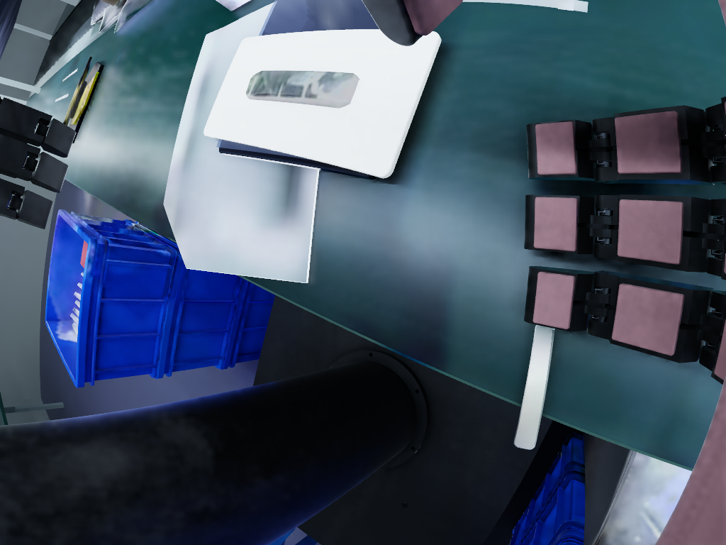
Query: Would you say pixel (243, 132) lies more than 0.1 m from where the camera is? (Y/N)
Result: Y
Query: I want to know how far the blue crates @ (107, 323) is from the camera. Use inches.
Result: ~28.1 in
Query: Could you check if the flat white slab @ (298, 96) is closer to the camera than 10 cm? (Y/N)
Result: N
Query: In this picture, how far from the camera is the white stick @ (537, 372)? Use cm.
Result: ~16.9 cm
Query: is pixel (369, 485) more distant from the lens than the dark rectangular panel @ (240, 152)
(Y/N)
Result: Y
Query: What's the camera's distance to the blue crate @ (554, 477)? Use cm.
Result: ~70.5 cm
